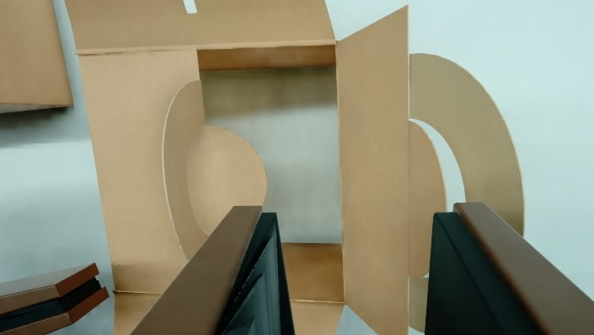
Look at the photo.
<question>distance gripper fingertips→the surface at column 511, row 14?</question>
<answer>about 19.5cm</answer>
